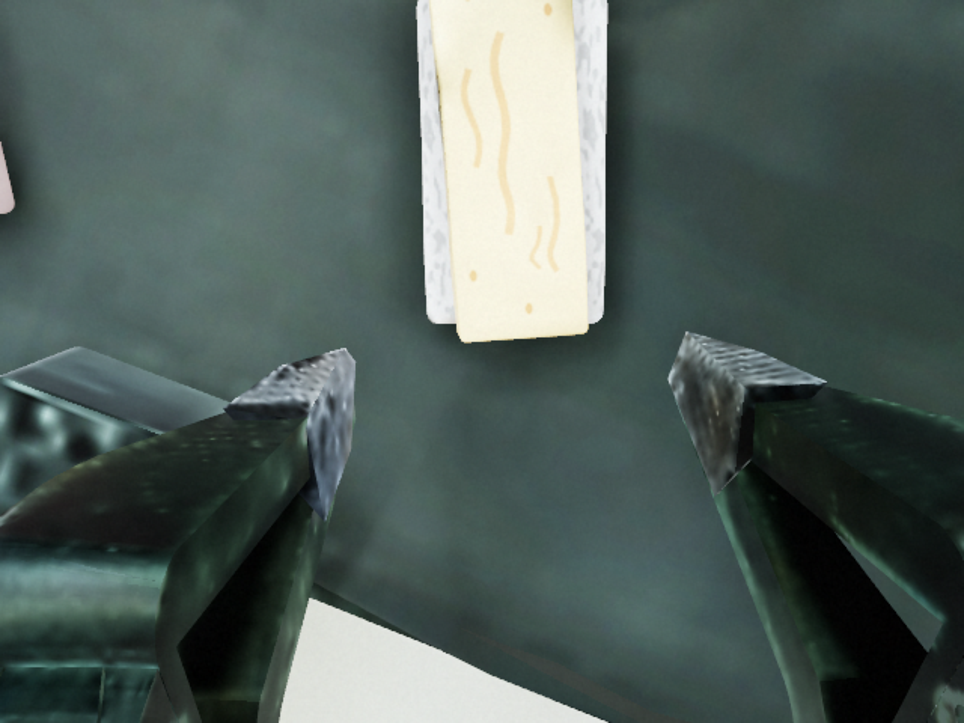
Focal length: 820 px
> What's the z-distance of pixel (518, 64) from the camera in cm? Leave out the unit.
14.8
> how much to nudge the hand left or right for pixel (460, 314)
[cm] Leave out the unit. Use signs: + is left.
0.9
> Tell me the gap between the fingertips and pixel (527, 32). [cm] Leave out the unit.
6.5
